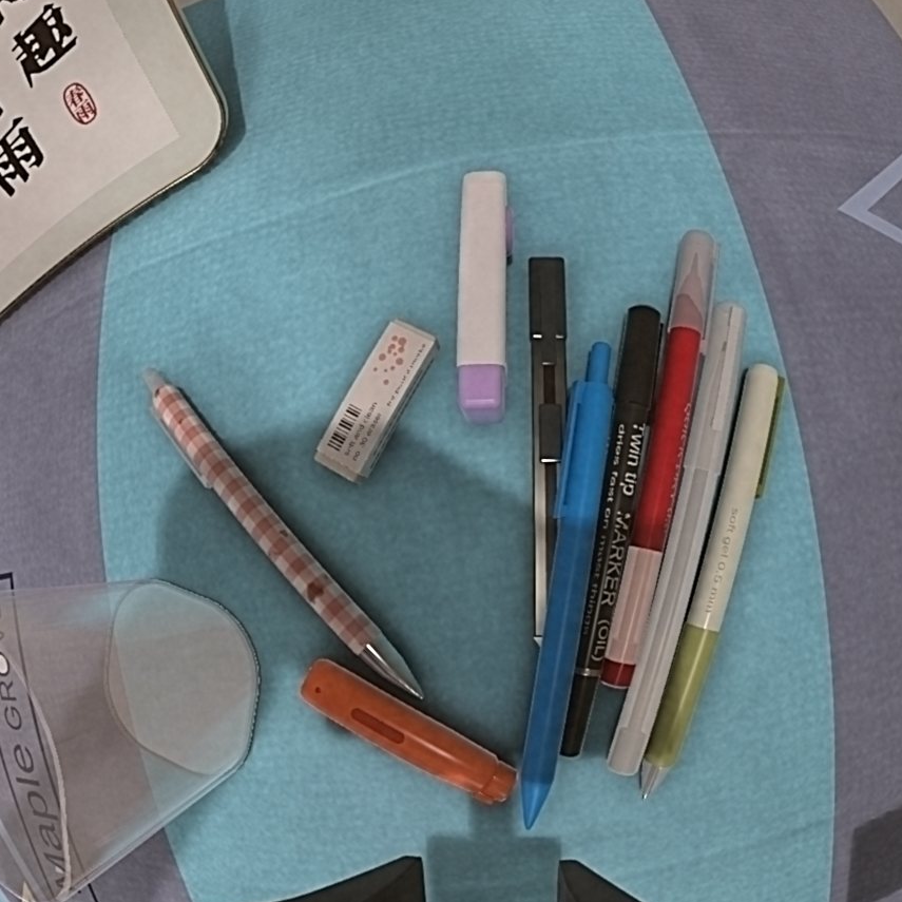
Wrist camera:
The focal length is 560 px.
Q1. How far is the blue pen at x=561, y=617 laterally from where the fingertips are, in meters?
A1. Right 0.016 meters.

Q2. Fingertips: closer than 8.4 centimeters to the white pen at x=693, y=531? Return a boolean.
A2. False

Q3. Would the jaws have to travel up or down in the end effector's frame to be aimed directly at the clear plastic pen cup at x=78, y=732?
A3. Up.

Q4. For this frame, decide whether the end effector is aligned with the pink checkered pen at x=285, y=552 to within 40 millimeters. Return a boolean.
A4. False

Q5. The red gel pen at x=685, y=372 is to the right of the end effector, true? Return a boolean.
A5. True

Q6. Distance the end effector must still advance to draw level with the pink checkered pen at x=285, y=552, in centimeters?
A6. 8.3 centimeters.

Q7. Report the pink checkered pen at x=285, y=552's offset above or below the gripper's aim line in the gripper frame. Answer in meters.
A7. Up 0.052 meters.

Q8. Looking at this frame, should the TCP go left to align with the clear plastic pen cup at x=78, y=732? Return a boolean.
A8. True

